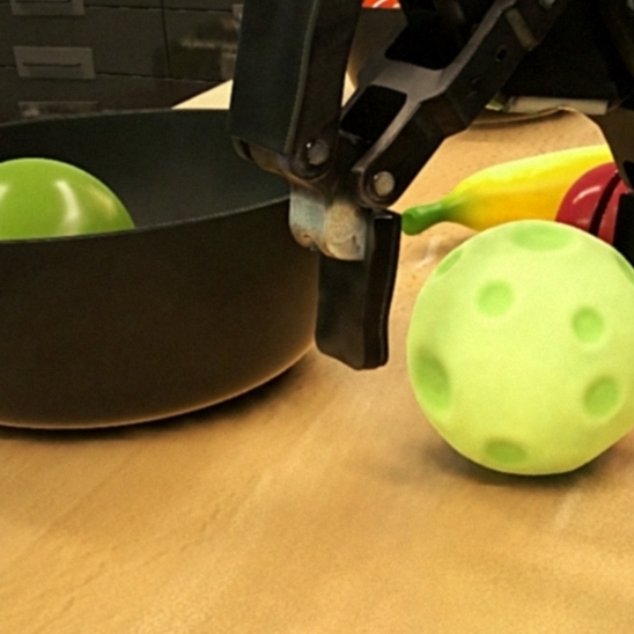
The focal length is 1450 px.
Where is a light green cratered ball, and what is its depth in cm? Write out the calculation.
Location: (543, 331)
Edge pixels: (458, 247), (608, 447)
Size in pixels = sqrt((608 - 458)**2 + (447 - 247)**2) = 250 px
Physical size ~ 6.2 cm
Distance = focal length * physical size / size in pixels = 1450 * 6.2 / 250 = 36.0 cm
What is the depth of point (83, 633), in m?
0.316
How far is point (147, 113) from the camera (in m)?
0.520
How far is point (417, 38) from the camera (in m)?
0.335
